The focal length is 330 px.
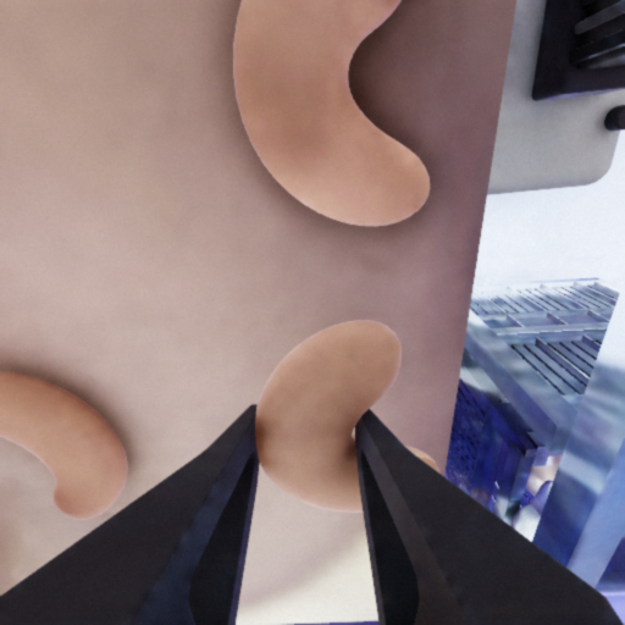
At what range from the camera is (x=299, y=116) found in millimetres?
93

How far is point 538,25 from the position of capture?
0.54m

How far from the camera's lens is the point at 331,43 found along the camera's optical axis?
8.7cm

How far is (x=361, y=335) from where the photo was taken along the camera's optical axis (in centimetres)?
8.8

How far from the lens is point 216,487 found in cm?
6.7

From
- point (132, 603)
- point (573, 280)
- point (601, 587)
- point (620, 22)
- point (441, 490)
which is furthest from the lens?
point (573, 280)

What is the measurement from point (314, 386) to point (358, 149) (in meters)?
0.07

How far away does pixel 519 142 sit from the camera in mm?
617

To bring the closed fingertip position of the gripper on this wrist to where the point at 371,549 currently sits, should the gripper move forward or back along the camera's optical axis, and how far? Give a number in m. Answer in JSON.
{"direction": "back", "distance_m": 0.025}

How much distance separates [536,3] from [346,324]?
29.72 inches

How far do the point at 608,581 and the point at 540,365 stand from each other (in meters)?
0.39

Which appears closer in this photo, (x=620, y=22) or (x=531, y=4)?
(x=620, y=22)

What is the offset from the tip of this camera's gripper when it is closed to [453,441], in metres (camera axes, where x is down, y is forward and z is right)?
(0.236, 0.584, 0.300)

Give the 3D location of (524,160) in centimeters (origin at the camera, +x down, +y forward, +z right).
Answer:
(-29.0, 63.0, 40.4)

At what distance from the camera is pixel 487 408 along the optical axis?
518 mm

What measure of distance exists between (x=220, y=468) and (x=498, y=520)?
53 mm

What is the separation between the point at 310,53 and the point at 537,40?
0.71 meters

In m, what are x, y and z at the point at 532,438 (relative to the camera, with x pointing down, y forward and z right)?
(0.167, 0.437, 0.292)

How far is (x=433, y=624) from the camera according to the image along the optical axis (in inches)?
1.92

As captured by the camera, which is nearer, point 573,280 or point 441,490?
point 441,490

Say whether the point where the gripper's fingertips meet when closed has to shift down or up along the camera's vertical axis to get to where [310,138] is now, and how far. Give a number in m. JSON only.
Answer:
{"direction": "up", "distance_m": 0.087}

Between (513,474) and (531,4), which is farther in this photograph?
(531,4)

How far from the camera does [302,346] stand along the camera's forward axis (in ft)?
0.31

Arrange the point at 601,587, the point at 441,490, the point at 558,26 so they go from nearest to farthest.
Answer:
the point at 441,490
the point at 558,26
the point at 601,587

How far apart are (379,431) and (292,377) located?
0.091 ft

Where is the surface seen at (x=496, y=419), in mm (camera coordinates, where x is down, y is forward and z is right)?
(162, 501, 278)

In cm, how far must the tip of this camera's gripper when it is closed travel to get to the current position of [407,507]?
5.9
